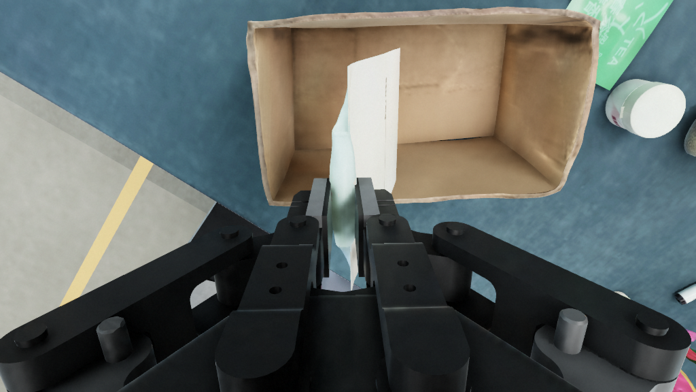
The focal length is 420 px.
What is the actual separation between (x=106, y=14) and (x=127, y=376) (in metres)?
0.441

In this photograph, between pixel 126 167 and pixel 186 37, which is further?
pixel 126 167

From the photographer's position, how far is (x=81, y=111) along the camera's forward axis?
0.447 m

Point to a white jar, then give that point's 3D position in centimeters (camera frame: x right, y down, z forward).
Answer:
(627, 90), at (28.8, -10.9, 42.8)

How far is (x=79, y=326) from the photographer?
0.260 ft

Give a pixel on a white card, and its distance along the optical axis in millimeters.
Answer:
(374, 76), 191 millimeters

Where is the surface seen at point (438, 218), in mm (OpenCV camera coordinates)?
(110, 28, 507)

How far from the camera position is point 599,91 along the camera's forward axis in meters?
0.449

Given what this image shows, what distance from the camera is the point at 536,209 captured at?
0.504m

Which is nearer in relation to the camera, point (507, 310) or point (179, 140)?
point (507, 310)

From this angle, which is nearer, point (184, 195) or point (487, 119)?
point (487, 119)

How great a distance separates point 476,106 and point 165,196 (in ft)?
3.647

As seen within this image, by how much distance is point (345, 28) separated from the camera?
414 millimetres

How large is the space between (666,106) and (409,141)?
9.95 inches

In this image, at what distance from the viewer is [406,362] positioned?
0.196 ft

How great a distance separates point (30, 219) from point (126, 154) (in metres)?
0.405

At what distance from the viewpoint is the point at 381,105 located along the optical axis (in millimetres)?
213

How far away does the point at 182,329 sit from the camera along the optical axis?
9.8 cm

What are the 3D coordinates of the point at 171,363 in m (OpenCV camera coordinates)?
(-0.030, 0.029, 0.072)
